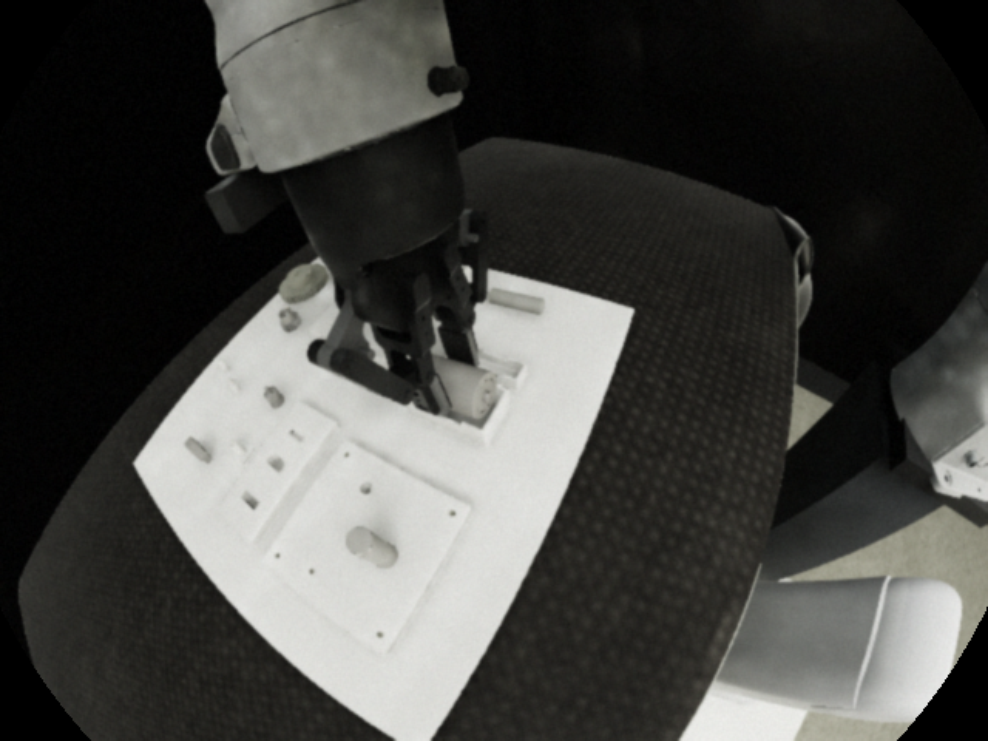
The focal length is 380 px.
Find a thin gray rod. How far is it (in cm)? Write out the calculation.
Position in the image: (525, 301)
Endpoints: (489, 295), (544, 307)
Size in pixels = √((544 - 489)² + (307 - 295)²) = 56 px
Actual size ≈ 5.2 cm
Depth = focal length × actual size / size in pixels = 380 × 5.2 / 56 = 35.3 cm
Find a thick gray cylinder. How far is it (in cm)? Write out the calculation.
Position in the image: (463, 391)
Endpoints: (453, 410), (467, 364)
Size in pixels = √((467 - 453)² + (410 - 364)²) = 48 px
Actual size ≈ 3.1 cm
Depth = focal length × actual size / size in pixels = 380 × 3.1 / 48 = 24.5 cm
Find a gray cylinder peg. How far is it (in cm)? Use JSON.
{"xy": [362, 547], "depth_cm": 17.3}
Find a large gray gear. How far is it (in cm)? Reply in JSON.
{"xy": [304, 283], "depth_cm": 38.2}
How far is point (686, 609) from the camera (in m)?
0.181
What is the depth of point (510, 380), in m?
0.280
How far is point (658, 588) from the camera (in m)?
0.192
